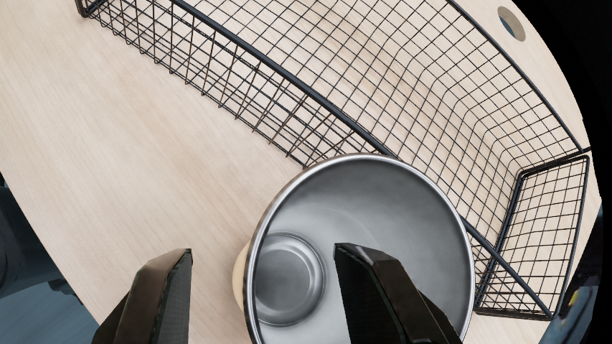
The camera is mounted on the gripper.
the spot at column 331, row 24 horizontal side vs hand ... right
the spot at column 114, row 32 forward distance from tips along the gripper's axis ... 15.9 cm
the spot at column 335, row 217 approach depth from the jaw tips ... 5.9 cm
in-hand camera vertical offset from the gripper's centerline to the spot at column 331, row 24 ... up 7.7 cm
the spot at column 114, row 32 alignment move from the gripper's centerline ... left 9.4 cm, up 7.5 cm
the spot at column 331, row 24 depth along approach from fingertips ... 19.4 cm
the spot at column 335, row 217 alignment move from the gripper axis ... right 3.7 cm, down 1.9 cm
